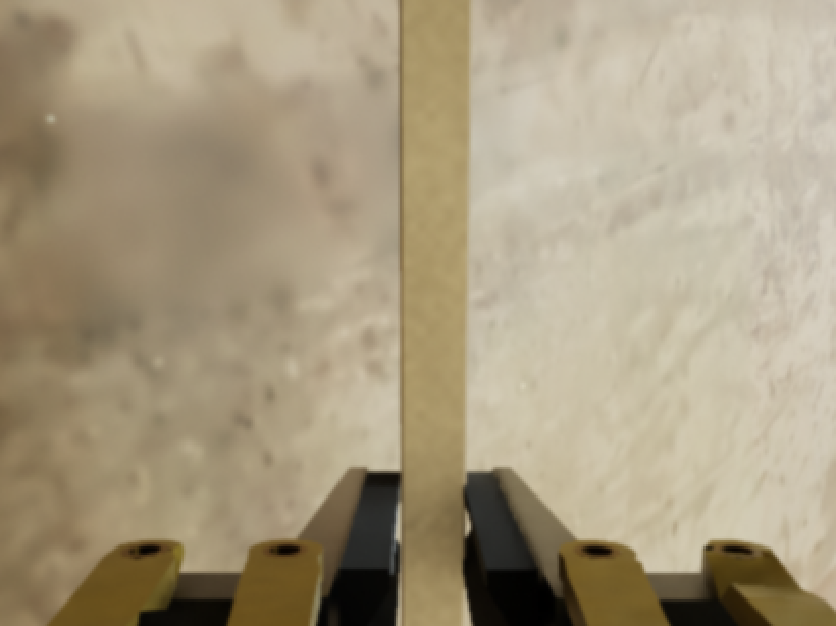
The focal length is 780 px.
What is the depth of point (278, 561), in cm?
9.8
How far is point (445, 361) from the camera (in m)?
0.160
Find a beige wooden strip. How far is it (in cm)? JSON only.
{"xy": [433, 327], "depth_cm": 15.9}
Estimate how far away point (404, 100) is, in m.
0.150
